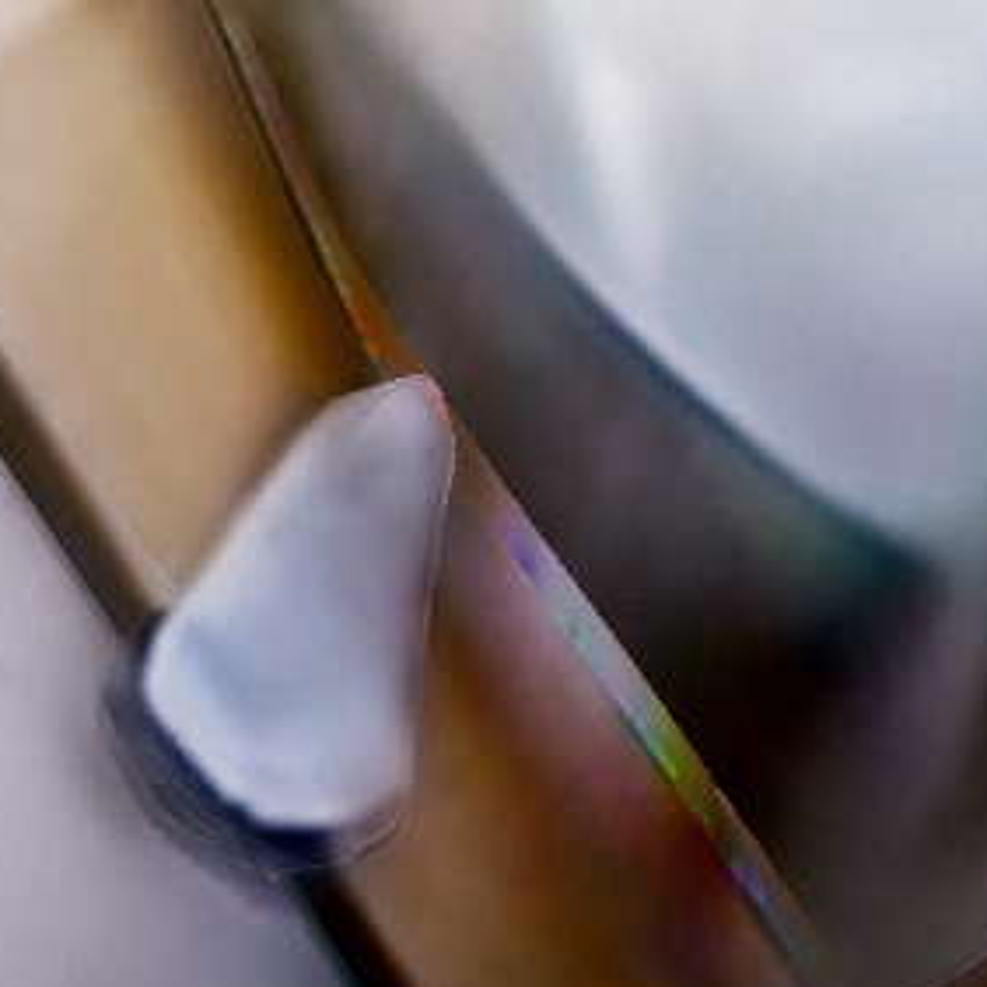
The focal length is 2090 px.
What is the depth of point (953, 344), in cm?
73.7
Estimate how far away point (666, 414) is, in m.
0.753
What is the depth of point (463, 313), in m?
0.707
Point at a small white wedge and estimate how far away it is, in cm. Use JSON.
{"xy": [208, 701], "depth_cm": 65.3}
